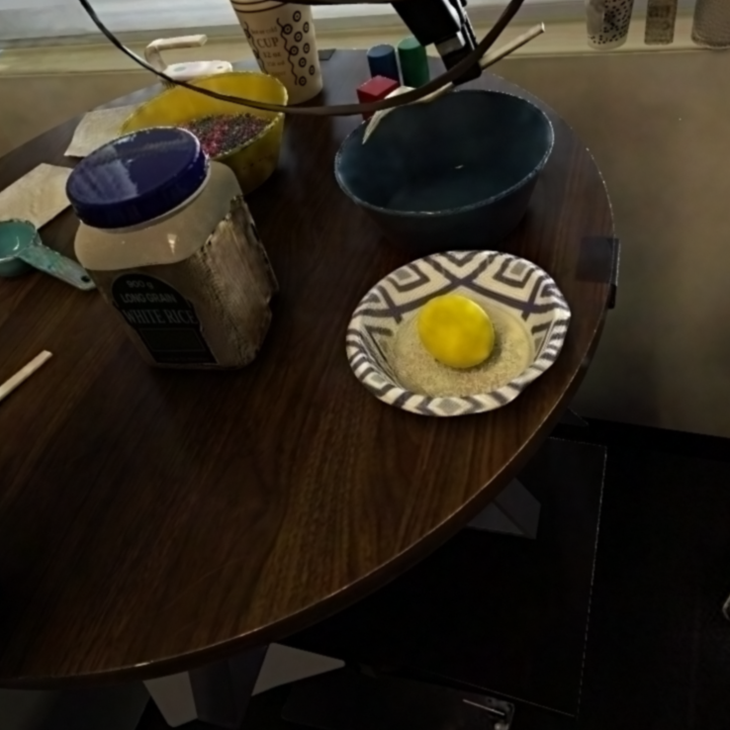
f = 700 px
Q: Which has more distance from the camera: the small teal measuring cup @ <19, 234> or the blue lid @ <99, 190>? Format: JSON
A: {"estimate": "small teal measuring cup"}
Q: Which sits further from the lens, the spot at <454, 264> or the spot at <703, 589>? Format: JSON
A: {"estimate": "spot at <703, 589>"}
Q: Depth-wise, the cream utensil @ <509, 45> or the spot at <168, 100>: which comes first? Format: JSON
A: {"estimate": "cream utensil @ <509, 45>"}
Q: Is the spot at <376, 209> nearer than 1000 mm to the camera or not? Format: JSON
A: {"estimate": true}
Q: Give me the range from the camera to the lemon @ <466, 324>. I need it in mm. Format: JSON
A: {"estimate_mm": 451}
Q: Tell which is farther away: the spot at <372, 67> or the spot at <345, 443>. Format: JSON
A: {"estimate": "spot at <372, 67>"}
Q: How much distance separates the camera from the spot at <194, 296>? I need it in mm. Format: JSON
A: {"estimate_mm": 470}
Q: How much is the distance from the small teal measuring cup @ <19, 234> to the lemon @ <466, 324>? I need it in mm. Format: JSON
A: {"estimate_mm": 490}
